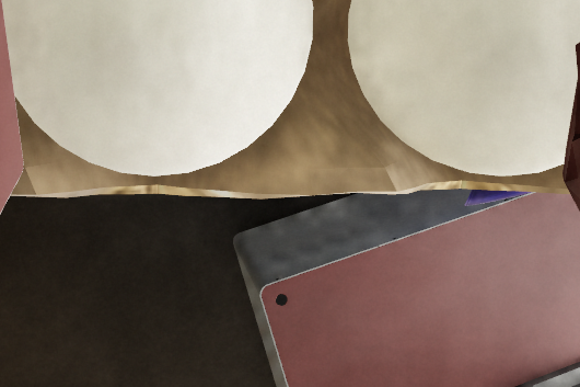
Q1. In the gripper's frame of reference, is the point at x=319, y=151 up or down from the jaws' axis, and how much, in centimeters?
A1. Shift 3.0 cm down.

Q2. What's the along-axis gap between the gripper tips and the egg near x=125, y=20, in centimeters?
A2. The egg near x=125, y=20 is 1.8 cm ahead.

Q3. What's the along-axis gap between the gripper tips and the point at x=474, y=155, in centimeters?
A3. The point at x=474, y=155 is 2.9 cm ahead.

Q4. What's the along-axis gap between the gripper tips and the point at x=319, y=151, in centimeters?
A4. The point at x=319, y=151 is 3.7 cm ahead.

